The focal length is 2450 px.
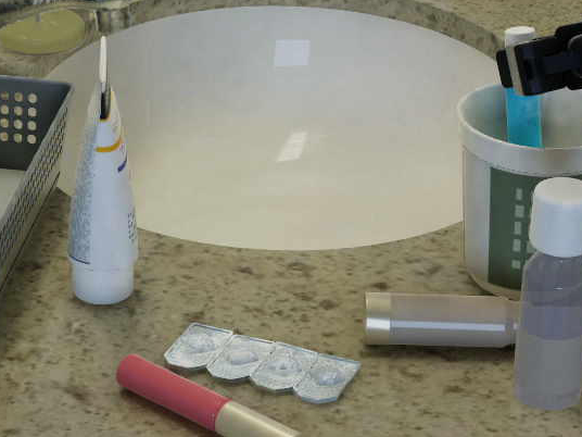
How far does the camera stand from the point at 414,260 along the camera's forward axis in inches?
55.65

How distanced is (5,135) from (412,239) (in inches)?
11.05

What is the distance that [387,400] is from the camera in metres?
1.273

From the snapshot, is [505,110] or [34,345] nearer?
[34,345]

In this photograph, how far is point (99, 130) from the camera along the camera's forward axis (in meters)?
1.291

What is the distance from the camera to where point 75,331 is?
1326 mm

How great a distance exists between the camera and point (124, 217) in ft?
4.355

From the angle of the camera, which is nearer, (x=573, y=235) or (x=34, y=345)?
(x=573, y=235)

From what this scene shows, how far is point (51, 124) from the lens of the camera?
1.419 metres

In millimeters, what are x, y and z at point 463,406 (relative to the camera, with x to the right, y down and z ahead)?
(89, 97, 1271)

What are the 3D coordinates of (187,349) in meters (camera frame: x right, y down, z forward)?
(-0.055, 0.070, 1.305)

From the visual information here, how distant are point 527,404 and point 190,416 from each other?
177 mm

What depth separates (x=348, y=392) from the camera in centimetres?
127.9

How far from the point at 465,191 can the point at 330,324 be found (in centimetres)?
10.8

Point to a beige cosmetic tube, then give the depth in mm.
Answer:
(463, 314), 1309 mm

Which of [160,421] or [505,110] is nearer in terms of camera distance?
[160,421]

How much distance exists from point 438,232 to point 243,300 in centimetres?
14.5

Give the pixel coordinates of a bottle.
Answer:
[552, 278]

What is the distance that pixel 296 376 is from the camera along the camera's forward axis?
1287 millimetres
